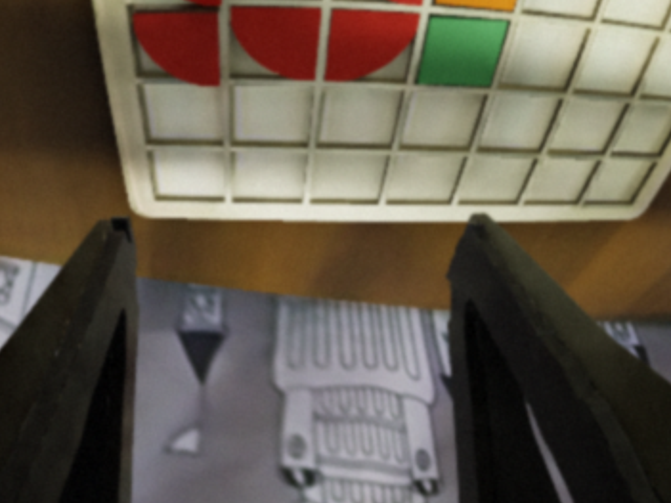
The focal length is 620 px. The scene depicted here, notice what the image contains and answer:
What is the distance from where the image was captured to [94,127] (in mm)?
198

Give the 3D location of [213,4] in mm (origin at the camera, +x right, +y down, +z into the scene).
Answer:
(-32, -66, 155)

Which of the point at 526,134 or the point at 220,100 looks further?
the point at 526,134

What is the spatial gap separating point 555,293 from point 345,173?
0.148 m

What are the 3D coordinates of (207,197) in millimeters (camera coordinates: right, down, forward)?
(-48, -20, 226)

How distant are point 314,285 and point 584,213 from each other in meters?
0.125

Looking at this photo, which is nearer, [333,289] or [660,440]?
[660,440]

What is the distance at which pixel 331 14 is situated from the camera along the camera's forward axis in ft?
0.541

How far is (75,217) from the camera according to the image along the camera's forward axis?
0.235 m

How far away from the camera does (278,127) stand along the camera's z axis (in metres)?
0.202

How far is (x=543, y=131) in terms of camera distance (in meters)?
0.214

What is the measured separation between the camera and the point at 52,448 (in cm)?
5.6

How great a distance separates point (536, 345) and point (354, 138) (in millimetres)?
146

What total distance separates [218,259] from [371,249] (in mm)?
66

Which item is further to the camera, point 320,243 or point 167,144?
point 320,243

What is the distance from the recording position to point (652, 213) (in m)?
0.269

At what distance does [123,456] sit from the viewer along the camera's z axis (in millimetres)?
88

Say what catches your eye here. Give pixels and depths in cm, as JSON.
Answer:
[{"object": "white grid board", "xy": [626, 69], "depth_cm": 19.4}]
